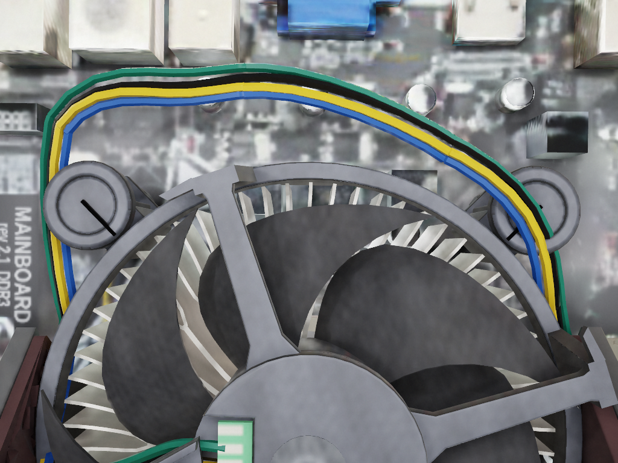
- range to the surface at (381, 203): 5.9 inches
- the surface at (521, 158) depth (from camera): 5.9 inches
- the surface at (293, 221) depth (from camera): 4.2 inches
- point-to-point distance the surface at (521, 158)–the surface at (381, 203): 1.3 inches
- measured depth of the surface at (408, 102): 5.5 inches
